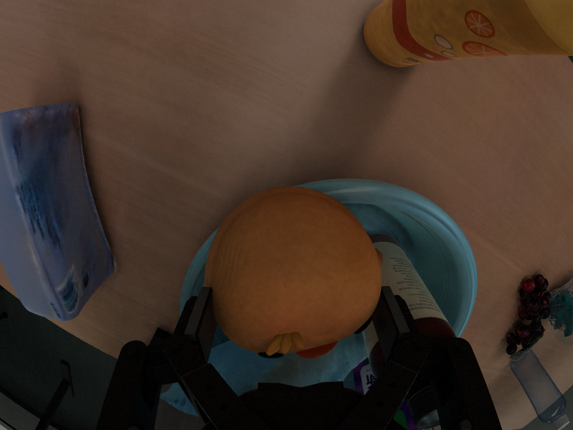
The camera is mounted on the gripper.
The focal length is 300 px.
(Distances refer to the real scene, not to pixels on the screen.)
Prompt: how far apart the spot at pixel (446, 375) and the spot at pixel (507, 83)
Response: about 292 mm

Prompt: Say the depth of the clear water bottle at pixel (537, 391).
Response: about 320 mm

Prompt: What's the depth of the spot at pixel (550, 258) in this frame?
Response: about 320 mm

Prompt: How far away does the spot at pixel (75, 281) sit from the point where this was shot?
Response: about 222 mm

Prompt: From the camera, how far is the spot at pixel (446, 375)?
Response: about 104 mm

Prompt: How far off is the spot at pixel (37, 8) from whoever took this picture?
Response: about 189 mm

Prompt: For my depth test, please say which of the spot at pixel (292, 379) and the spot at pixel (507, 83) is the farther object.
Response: the spot at pixel (507, 83)

